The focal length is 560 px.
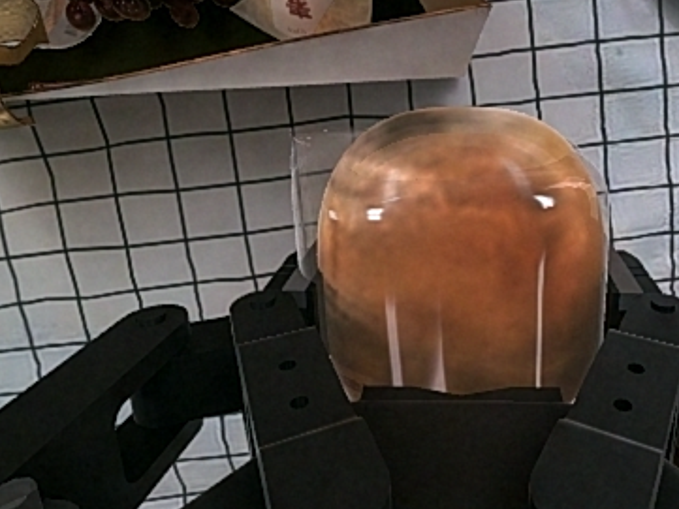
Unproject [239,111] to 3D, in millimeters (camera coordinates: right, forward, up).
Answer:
(-70, 441, 111)

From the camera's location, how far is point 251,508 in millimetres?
74

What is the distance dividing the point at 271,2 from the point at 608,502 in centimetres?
36.4

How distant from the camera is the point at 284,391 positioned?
83mm

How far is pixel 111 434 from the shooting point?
0.100m

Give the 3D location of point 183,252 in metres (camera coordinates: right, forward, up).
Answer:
(-0.115, 0.487, 0.006)

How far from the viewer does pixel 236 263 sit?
480 mm

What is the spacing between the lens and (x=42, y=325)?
534 mm

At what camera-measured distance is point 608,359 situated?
7.9 cm

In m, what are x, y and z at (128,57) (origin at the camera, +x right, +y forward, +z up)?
(-0.150, 0.445, 0.150)

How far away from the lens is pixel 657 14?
0.345 metres

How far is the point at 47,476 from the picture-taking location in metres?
0.089

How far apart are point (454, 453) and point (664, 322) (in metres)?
0.050

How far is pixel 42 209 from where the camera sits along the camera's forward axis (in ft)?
1.647
